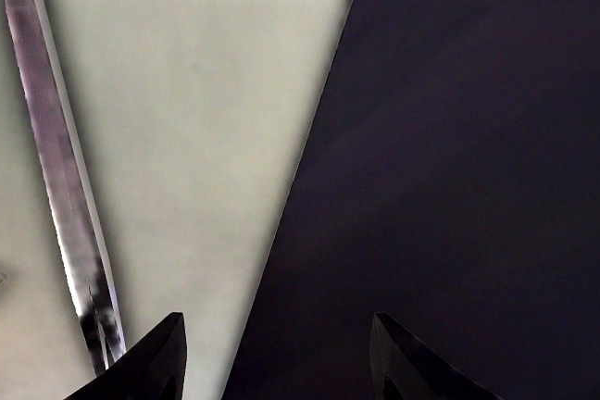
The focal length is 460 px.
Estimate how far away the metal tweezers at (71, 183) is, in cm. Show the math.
Physical size ~ 1.3 cm
Opposite edges: (46, 189), (88, 180)
Size in the image = sqrt((88 - 46)**2 + (189 - 180)**2) = 43 px
Depth = focal length * physical size / size in the image = 460 * 1.3 / 43 = 13.9 cm
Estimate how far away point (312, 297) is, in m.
0.162
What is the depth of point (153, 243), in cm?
15.8
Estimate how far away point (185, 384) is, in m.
0.181
